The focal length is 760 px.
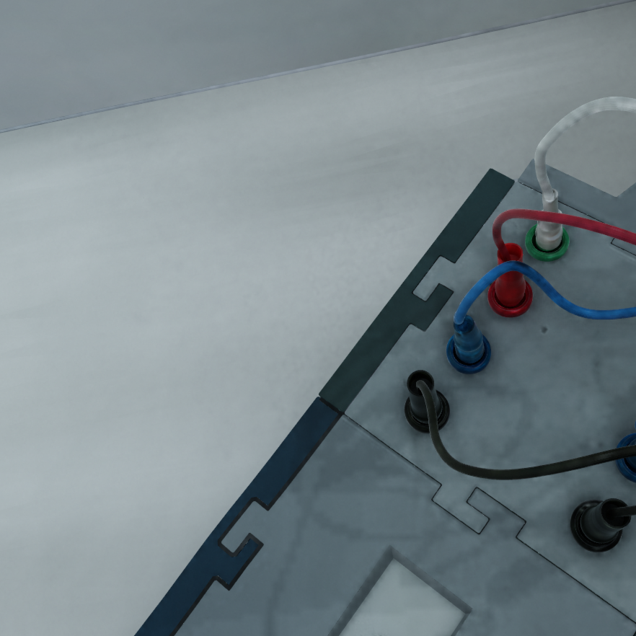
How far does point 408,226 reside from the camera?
362 millimetres

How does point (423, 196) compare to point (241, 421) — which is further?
point (423, 196)

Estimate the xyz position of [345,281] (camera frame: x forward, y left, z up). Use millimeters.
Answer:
(358, -13, 17)

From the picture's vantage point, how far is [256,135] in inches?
15.73

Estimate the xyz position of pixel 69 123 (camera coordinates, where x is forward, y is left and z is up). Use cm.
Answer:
(42.8, 14.0, 11.0)

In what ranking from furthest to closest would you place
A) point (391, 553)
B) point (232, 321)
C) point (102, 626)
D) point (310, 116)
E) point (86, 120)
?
point (86, 120)
point (310, 116)
point (232, 321)
point (102, 626)
point (391, 553)

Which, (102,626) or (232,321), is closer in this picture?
(102,626)

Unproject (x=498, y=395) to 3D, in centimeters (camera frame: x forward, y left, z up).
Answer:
(23.5, -5.5, -2.4)

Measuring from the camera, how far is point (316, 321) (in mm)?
353

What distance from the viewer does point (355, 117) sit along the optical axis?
391 millimetres

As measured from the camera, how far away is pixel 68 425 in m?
0.36

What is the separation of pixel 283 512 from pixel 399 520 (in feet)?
0.12

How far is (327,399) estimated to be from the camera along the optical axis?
24.5cm

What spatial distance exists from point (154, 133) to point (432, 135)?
150 mm

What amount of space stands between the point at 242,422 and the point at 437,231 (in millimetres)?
126

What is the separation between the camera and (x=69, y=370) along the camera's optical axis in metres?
0.37

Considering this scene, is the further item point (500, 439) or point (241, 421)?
point (241, 421)

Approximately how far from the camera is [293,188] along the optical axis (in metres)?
0.38

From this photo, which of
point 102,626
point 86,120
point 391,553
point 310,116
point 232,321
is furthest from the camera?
point 86,120

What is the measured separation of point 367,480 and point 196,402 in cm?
13.7

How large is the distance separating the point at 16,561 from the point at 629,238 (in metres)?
0.29

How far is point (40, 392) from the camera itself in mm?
367

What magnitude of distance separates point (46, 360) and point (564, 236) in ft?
0.83
